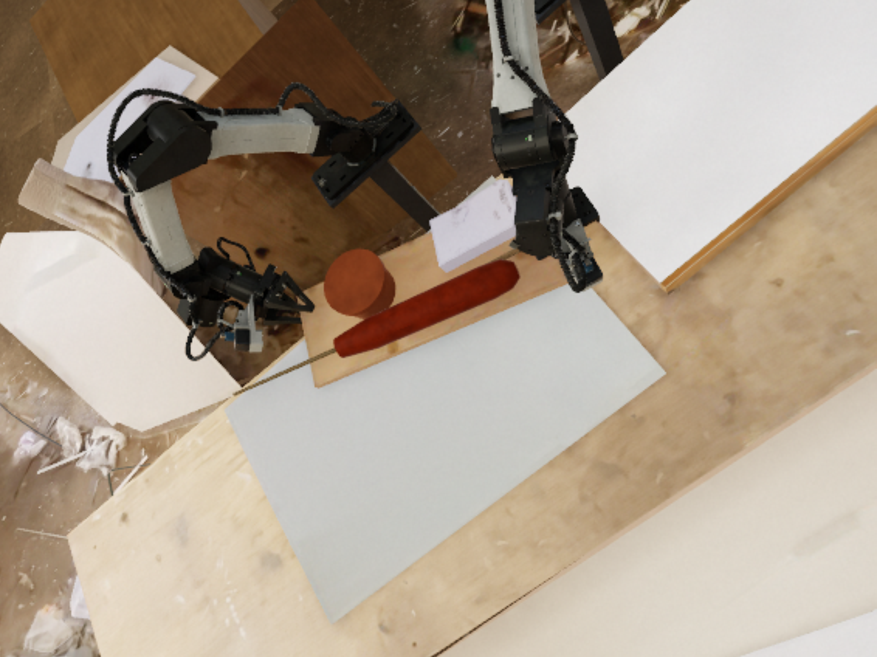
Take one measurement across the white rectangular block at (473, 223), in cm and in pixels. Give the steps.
Physical span ≈ 8.5 cm
Edges: (463, 203), (487, 249)
Span in pixels = √((487 - 463)² + (249 - 203)²) = 52 px
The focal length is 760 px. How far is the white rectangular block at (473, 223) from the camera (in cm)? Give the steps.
Distance = focal length · physical span / span in pixels = 760 · 8.5 / 52 = 124.2 cm
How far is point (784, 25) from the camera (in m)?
1.027
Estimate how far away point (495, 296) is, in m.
1.122
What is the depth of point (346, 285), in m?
1.212
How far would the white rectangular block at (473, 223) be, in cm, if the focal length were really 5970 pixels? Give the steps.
Distance = focal length · physical span / span in pixels = 5970 · 8.5 / 52 = 975.9 cm
